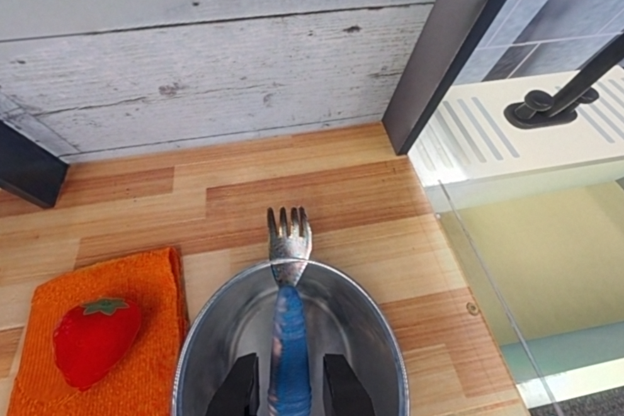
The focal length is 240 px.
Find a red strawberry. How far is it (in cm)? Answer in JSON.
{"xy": [98, 327], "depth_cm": 13.4}
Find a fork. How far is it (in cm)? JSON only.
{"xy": [288, 389], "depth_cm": 13.1}
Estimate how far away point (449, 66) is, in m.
0.16
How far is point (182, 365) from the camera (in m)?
0.12
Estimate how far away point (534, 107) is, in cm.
23.8
